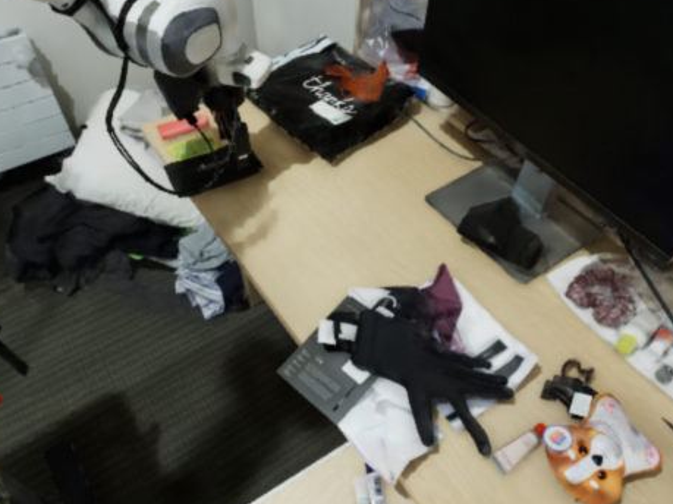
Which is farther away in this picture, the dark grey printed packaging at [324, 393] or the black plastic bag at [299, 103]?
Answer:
The black plastic bag.
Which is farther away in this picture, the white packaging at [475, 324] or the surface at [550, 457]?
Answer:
The white packaging at [475, 324].
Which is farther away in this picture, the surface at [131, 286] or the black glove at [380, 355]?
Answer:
The surface at [131, 286].
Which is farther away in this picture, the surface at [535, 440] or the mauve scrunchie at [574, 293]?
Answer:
The mauve scrunchie at [574, 293].
